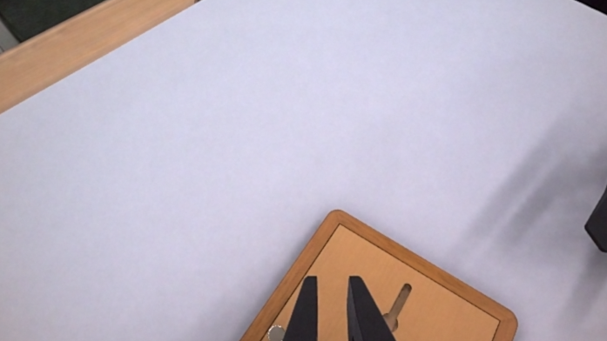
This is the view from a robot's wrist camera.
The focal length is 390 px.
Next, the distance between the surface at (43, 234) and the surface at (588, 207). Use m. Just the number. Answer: 0.370
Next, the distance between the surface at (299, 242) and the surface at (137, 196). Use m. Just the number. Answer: 0.119
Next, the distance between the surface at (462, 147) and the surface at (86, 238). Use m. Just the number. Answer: 0.273
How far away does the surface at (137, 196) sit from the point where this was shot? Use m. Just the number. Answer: 0.275
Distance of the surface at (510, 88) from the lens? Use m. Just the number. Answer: 0.322
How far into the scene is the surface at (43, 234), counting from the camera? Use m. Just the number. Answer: 0.262
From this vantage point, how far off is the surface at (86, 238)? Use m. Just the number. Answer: 0.260
